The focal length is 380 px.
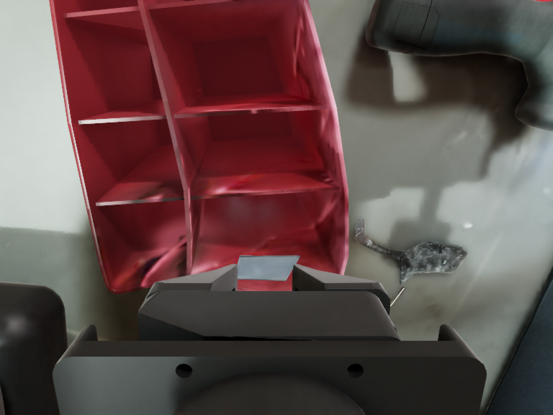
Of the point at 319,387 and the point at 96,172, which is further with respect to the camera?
the point at 96,172

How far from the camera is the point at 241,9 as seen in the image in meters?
0.210

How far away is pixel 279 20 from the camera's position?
0.820ft

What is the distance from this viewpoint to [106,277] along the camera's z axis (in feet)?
0.755

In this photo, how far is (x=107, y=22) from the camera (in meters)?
0.210

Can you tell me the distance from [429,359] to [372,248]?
0.286 m

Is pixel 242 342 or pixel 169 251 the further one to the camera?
pixel 169 251

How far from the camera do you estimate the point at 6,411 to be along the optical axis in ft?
0.907

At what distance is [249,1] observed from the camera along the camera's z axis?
19.5cm

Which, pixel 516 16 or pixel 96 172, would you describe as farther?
pixel 516 16

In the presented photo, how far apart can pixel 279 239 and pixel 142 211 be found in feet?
0.347

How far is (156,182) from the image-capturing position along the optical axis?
247mm

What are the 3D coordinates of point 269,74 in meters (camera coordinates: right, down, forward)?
(-0.006, -0.110, 0.319)

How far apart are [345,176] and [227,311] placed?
5.09 inches

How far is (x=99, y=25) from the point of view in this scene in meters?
0.215

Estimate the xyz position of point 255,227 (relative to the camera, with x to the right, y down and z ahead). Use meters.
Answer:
(-0.017, 0.016, 0.303)

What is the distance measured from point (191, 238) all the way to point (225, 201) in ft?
0.339

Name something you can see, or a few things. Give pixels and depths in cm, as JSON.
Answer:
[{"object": "flat white square", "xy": [258, 264], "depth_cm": 18.6}]
